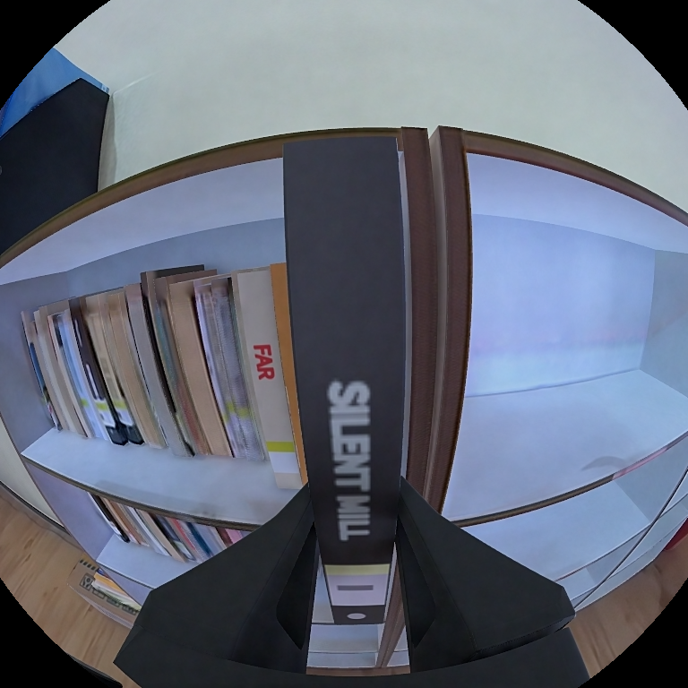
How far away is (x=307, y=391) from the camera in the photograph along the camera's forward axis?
0.226 feet

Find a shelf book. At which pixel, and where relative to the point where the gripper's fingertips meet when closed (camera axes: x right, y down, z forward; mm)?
(234, 345), offset (-109, -54, 160)

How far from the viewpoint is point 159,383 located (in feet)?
0.888

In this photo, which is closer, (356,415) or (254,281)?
(356,415)

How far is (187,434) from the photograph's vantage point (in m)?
0.297

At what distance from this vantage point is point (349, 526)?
80 mm

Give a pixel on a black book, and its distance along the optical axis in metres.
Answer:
(367, 243), 0.060 metres

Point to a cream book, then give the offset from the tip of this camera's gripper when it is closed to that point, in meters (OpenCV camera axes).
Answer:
(273, 417), offset (-0.065, 0.008, 0.135)

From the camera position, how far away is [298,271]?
0.204ft

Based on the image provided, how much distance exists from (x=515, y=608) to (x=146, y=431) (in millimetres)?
409

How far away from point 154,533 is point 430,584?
0.577 m

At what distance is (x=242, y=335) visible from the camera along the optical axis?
0.257m

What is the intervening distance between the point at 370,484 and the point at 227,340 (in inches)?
8.76

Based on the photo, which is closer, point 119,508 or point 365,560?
point 365,560

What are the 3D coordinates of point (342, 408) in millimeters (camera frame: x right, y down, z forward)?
(0, 16, 70)

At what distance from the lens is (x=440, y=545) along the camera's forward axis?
0.159 ft

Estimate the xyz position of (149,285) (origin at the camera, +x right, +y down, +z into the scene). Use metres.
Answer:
(-0.198, -0.060, 0.241)

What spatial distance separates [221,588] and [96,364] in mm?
385

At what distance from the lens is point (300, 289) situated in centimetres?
6.3

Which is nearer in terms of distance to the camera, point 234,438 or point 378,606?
point 378,606
